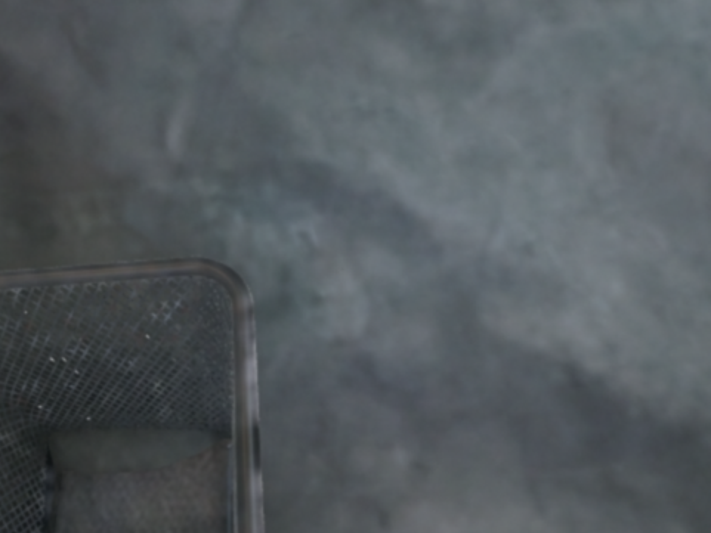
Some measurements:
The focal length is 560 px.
Question: The point at (247, 293) — depth?
Answer: approximately 13 centimetres

Question: the depth at the point at (175, 114)?
Answer: approximately 22 centimetres

Question: Distance of the point at (354, 306) from the lens?
Answer: approximately 22 centimetres

